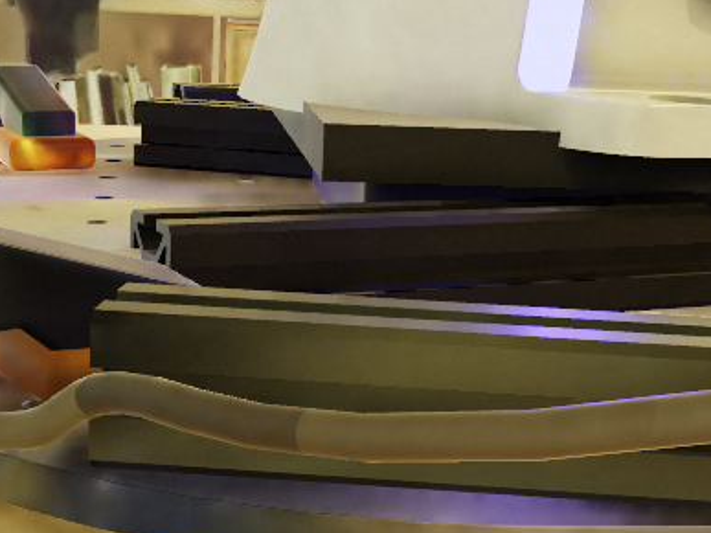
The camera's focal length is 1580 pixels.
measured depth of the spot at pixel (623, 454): 18.9 centimeters
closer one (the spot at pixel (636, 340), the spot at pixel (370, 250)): The spot at pixel (636, 340)
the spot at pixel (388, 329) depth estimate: 19.0 centimeters
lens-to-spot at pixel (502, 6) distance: 30.8 centimeters
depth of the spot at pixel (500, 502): 19.0 centimeters
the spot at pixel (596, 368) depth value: 18.7 centimeters
